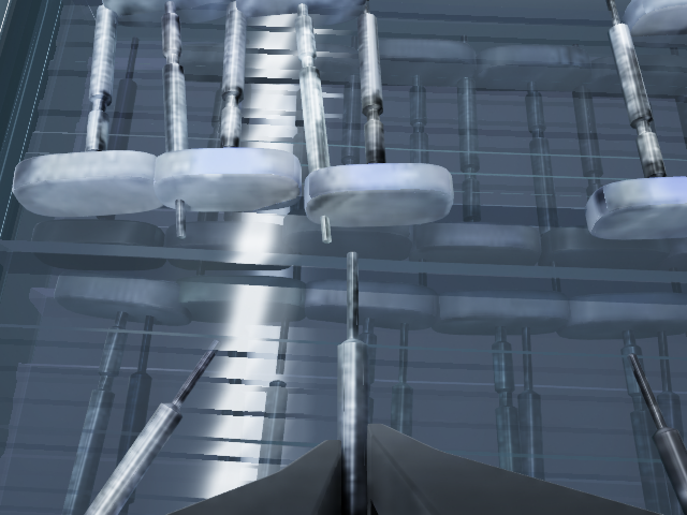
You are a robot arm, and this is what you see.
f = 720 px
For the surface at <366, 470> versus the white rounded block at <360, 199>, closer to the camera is the surface at <366, 470>.
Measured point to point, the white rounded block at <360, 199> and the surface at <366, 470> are 0.073 m apart.
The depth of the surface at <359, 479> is 0.119 m.
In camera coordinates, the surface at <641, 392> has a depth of 0.165 m.
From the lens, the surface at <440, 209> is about 0.180 m away.
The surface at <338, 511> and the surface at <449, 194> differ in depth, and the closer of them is the surface at <338, 511>.
